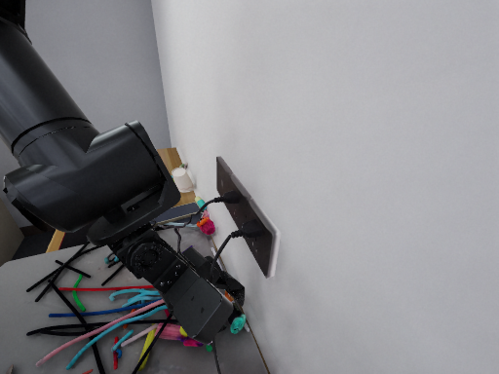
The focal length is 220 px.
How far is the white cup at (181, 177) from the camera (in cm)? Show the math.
True span ~ 10.2 cm
Endpoints: (176, 168), (188, 191)
Span in pixels = sqrt((188 - 176)**2 + (191 - 168)**2) = 26 px
Depth = focal length * true span / span in pixels = 220 * 10.2 / 26 = 86.3 cm
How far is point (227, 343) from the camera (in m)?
0.41
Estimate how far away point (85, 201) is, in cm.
20.7
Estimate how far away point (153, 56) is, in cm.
143.8
